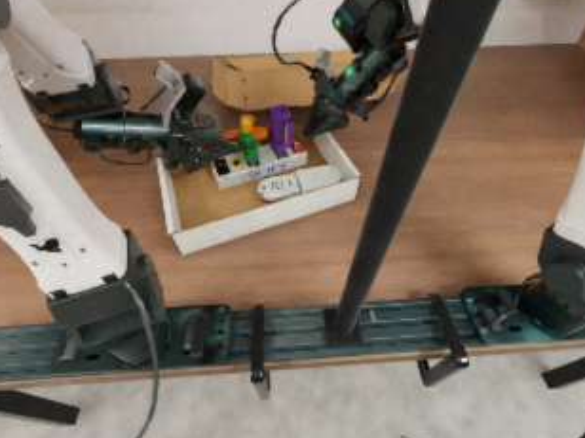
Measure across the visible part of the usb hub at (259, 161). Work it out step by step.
Actual size: about 16.8 cm
Edge pixels: (214, 175), (303, 148)
Size in pixels = sqrt((303 - 214)^2 + (175 - 148)^2) = 93 px
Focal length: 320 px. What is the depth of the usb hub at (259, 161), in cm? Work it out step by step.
Distance = focal length * actual size / size in pixels = 320 * 16.8 / 93 = 57.8 cm
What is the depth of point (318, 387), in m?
1.002
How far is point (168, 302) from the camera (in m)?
0.437
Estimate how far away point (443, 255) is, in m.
0.484
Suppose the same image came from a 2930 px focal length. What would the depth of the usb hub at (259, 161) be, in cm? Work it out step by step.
Distance = focal length * actual size / size in pixels = 2930 * 16.8 / 93 = 529.3 cm
